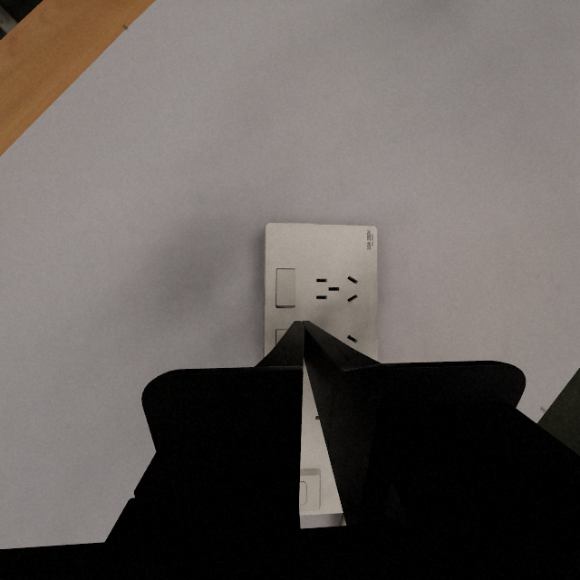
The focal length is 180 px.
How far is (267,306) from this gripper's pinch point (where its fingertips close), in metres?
0.04

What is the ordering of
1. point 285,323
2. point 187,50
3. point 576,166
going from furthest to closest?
point 576,166 → point 187,50 → point 285,323

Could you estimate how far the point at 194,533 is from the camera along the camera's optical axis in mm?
28

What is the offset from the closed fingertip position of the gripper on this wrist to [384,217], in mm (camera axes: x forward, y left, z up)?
(60, -80, 90)

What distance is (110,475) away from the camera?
152mm

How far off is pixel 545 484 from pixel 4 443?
0.30 meters

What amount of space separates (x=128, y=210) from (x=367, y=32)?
0.27m

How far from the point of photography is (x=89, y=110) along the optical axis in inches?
6.05

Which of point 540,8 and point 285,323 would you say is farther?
point 540,8

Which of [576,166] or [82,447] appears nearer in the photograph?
[82,447]

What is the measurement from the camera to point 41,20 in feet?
0.56

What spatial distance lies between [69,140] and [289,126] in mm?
183

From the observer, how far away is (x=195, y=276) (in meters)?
0.16

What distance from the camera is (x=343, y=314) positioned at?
0.14 meters

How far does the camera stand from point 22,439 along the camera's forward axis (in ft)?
0.49

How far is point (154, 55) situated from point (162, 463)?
277mm

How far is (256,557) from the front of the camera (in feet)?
0.09

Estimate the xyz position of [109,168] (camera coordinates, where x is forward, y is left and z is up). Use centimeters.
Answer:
(15.5, 15.1, 10.2)

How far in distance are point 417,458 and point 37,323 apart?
256 millimetres

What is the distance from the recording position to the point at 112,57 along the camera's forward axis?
154mm

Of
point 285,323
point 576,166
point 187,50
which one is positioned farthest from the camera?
point 576,166

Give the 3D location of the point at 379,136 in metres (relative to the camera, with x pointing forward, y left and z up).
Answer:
(0.169, -0.082, 0.140)

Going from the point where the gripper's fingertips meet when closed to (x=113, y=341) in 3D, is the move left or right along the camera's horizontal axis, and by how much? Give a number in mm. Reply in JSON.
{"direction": "left", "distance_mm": 153}

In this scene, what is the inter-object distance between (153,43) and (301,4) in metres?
0.14

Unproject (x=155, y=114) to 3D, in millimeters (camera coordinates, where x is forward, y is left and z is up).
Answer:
(157, 114, 149)

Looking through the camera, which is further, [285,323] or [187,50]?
[187,50]

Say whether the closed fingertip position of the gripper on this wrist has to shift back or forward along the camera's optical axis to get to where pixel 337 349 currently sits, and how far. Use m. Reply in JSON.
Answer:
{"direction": "back", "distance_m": 0.041}
